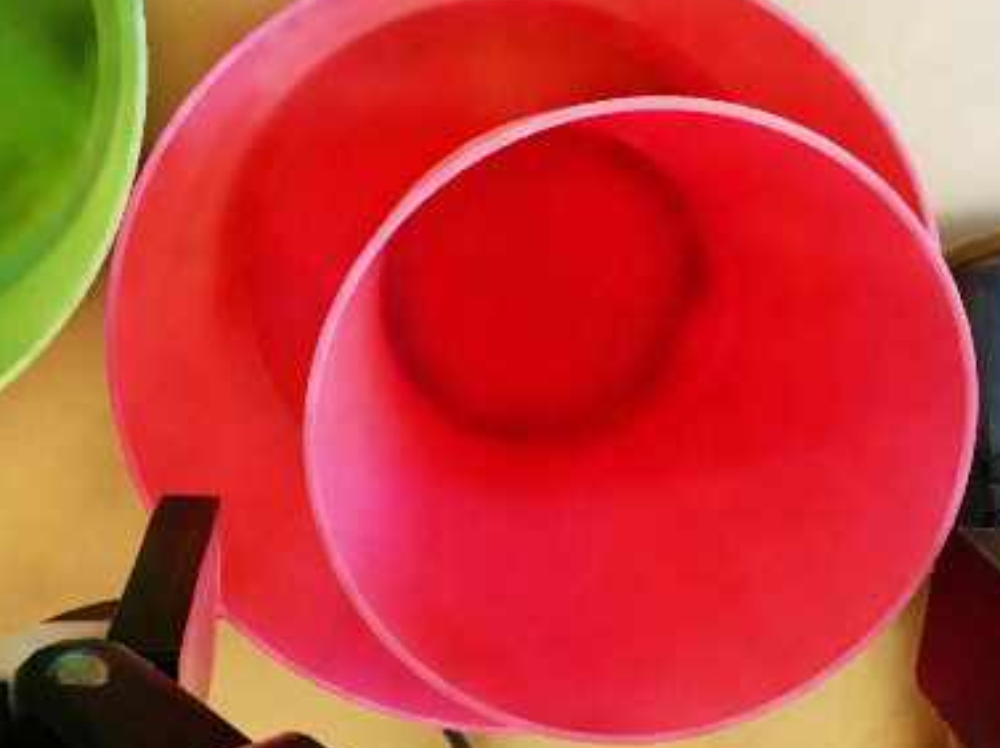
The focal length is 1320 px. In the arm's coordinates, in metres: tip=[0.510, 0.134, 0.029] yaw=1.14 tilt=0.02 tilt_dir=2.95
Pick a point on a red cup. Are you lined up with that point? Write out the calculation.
Red cup: at (595, 547)
Where the gripper would land: (499, 383)
Offset right in the image ≈ 0.011 m
Offset up in the image ≈ -0.012 m
Image right, in the arm's axes = (cos(yaw), sin(yaw)) = (cos(1.14), sin(1.14)) = (0.418, 0.909)
Image up, in the arm's axes = (-sin(yaw), cos(yaw)) = (-0.909, 0.418)
Move = offset right × image right + offset up × image up = 0.011 × (0.418, 0.909) + (-0.012) × (-0.909, 0.418) = (0.016, 0.005) m
Target = tip + move = (0.510, 0.134) + (0.016, 0.005) = (0.526, 0.139) m
Distance to move = √(0.016² + 0.005²) = 0.017 m
Lined up (within 0.02 m)? 0.017 < 0.02, so yes
